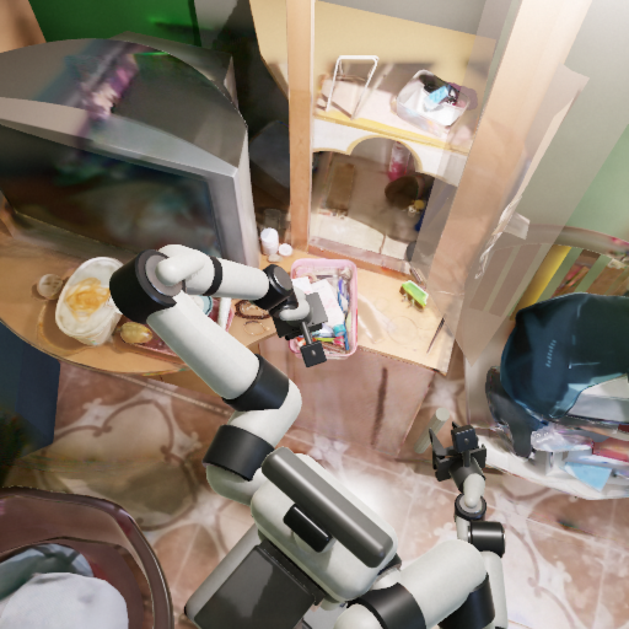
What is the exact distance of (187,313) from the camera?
95.1 cm

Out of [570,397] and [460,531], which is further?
[570,397]

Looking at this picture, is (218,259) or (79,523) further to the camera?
(79,523)

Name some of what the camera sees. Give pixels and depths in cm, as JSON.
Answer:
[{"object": "white container", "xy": [84, 316], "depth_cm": 148.8}]

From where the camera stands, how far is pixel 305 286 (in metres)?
1.551

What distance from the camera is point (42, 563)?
183.0 cm

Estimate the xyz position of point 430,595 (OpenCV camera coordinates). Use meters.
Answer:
(0.154, 0.372, 0.919)

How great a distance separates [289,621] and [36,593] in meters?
1.127

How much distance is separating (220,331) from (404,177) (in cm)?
87.0

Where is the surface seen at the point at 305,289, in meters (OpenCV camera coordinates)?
(-0.021, -0.056, 1.548)

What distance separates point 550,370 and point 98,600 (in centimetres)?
126.1

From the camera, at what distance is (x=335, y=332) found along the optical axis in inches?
58.84

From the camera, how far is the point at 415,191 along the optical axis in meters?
1.693

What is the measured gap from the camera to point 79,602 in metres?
1.757

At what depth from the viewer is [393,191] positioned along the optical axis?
168.2cm

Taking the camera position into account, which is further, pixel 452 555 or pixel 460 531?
pixel 460 531

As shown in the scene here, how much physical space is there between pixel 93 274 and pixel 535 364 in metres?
1.025

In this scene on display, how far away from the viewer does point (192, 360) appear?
38.19 inches
